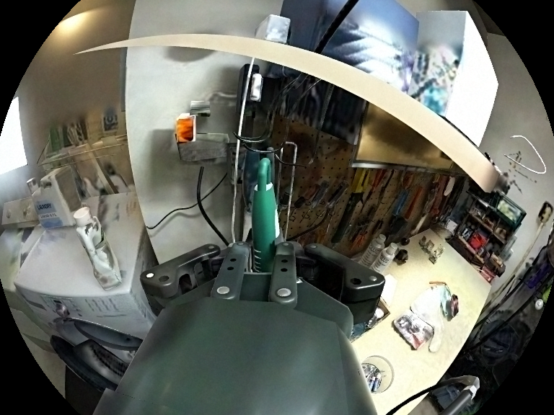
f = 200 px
(1) Quick one: how much further out is the large white jug seen at column 58, row 199 than the small white jug seen at column 84, row 220?
Solution: 0.138 m
(2) Quick one: how much further out is the surface at column 107, row 194 than the surface at column 436, row 292?
Solution: 0.287 m
(3) Quick one: how much further out is the surface at column 63, row 164 than the surface at column 156, row 297?
Solution: 0.519 m
(4) What's the range from the camera to the surface at column 469, row 254?
Solution: 0.813 m
(5) Does the camera see the surface at column 290, row 226 from a shorter distance than the surface at column 275, row 229?
Solution: no
(6) What is the distance between the small white jug seen at column 84, row 220 and the surface at column 107, row 194, measured point to point?
Solution: 0.720 m
(7) Between the surface at column 63, row 164 and the large white jug seen at column 58, row 199, what's the distance?
Solution: 0.329 m
